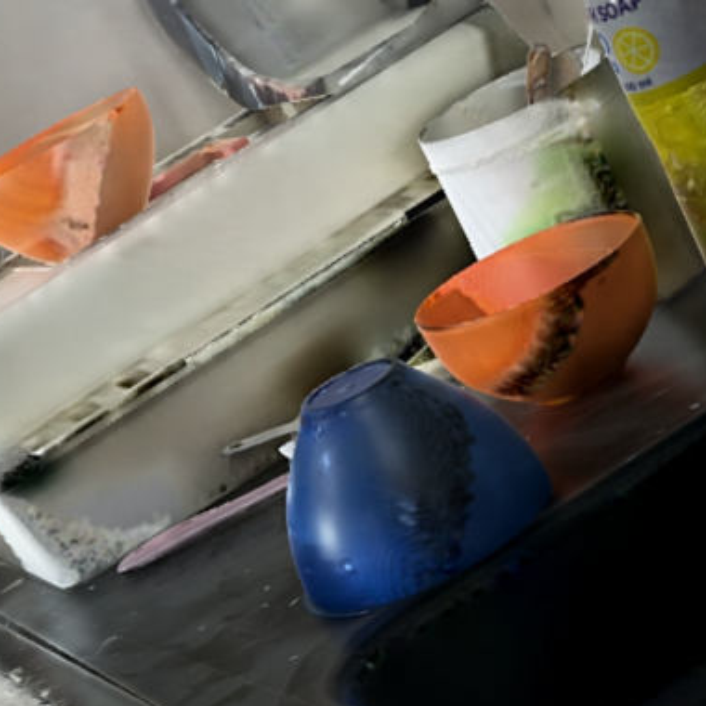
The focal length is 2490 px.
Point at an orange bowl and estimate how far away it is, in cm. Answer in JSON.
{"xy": [580, 327], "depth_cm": 118.2}
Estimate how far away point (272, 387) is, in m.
1.367
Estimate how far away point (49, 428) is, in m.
1.321
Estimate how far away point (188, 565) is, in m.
1.293
